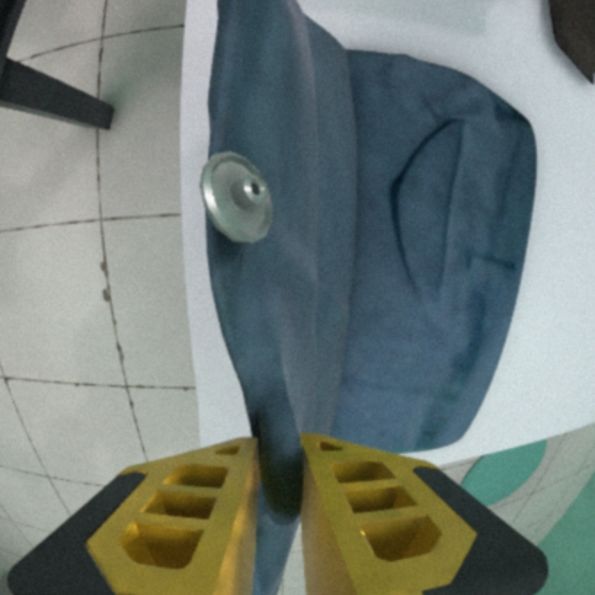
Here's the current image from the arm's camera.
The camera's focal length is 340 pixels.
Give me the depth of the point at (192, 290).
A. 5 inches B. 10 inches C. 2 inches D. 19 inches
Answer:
B.
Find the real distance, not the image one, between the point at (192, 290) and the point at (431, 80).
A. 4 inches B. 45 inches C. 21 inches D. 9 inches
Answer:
D.
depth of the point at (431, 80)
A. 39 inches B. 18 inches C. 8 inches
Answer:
C.
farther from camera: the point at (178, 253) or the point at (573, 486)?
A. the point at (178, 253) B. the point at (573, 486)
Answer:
B.
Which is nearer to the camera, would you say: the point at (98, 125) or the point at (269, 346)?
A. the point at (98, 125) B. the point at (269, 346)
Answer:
B.
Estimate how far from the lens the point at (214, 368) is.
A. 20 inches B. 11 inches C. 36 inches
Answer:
B.
